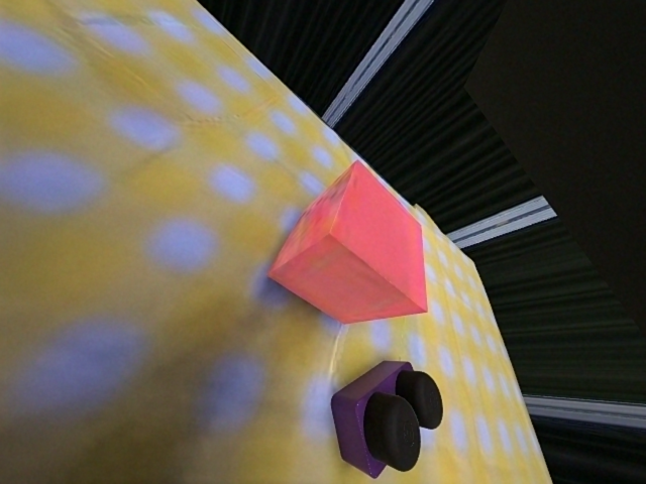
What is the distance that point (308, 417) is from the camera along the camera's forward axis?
0.338 feet

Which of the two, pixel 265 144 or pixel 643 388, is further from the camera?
pixel 643 388

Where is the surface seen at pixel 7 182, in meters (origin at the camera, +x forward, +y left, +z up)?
(0.072, 0.121, 0.023)

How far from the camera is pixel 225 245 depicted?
11.3cm

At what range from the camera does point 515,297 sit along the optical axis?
1.608 feet

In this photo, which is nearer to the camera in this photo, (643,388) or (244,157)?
(244,157)

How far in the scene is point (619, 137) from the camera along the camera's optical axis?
0.063 feet

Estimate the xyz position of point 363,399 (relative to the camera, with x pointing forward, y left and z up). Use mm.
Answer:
(104, -23, -87)

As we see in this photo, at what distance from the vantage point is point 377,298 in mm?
103

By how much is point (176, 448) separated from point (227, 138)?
17.6cm

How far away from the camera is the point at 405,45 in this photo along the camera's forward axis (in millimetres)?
407

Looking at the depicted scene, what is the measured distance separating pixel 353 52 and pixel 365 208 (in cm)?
54.7

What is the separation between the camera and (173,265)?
0.307ft

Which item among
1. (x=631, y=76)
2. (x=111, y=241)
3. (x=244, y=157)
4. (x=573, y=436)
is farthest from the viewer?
(x=573, y=436)

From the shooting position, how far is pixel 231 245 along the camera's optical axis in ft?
0.377

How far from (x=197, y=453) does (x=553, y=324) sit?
0.726 metres

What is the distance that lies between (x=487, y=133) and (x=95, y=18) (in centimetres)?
58.8
